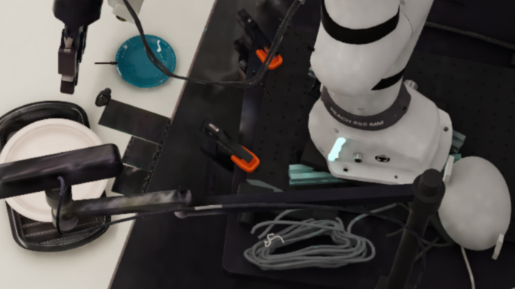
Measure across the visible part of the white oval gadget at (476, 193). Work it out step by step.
True span ≈ 14.0 cm
Endpoints: (468, 249), (482, 158)
Apparent span = √((482 − 468)² + (249 − 158)²) = 92 px
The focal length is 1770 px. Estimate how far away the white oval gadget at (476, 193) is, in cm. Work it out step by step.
Distance = focal length × true span ÷ apparent span = 1770 × 14.0 ÷ 92 = 269.3 cm
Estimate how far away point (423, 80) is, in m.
2.858
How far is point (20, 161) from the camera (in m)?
2.257
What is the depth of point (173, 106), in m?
2.842
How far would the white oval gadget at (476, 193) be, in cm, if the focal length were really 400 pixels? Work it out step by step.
Distance = focal length × true span ÷ apparent span = 400 × 14.0 ÷ 92 = 60.9 cm
